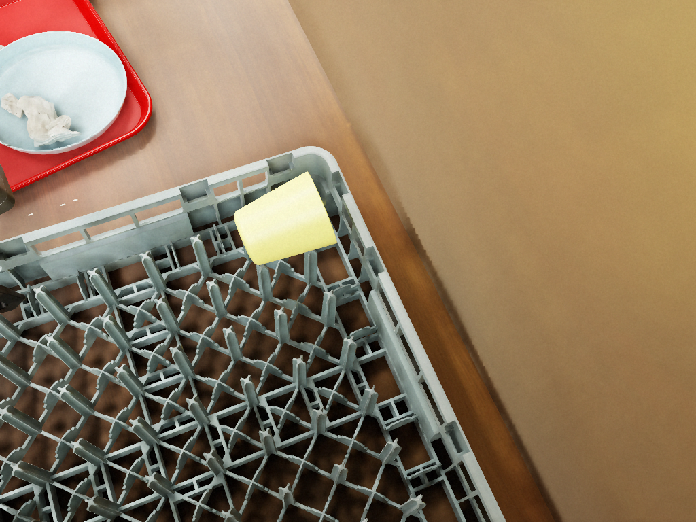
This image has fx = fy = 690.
Edge to edge, the yellow cup at (304, 230) spans 8.4 centimetres.
Judging by eye, the gray dishwasher rack at (62, 270) is 74.0 centimetres from the camera.
